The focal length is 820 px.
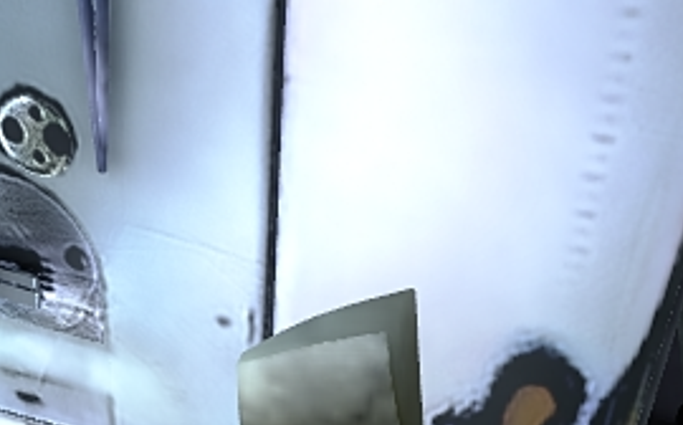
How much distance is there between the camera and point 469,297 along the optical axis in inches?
8.81

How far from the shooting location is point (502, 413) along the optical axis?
0.238 metres

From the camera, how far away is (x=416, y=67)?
199 mm

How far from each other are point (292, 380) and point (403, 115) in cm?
13.2

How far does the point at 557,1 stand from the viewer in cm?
18.2

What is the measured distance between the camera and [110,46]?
0.725ft

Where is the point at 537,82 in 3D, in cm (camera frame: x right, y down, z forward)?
(4.7, -3.1, 19.1)

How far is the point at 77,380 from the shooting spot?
0.284 meters

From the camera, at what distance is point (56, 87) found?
0.761 feet

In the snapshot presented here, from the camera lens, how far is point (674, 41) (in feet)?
0.584

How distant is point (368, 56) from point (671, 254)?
90mm

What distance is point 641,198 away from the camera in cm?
19.7

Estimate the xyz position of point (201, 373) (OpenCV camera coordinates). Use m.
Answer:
(-0.045, 0.051, 0.265)

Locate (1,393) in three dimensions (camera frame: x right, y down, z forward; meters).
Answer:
(-0.121, 0.064, 0.299)
